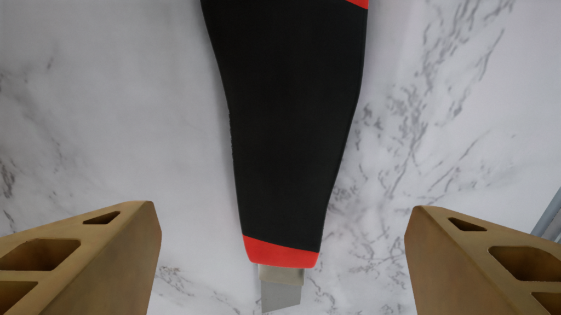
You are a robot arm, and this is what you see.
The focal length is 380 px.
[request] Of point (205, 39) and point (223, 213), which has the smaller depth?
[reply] point (205, 39)
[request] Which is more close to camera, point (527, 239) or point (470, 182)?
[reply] point (527, 239)
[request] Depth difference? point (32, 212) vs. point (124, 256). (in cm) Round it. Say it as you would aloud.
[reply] nine centimetres
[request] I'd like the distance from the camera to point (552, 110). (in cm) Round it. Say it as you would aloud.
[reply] twelve centimetres
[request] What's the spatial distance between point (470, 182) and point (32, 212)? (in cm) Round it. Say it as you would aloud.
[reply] eighteen centimetres
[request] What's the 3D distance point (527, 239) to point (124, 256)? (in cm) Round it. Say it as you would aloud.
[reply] eight centimetres
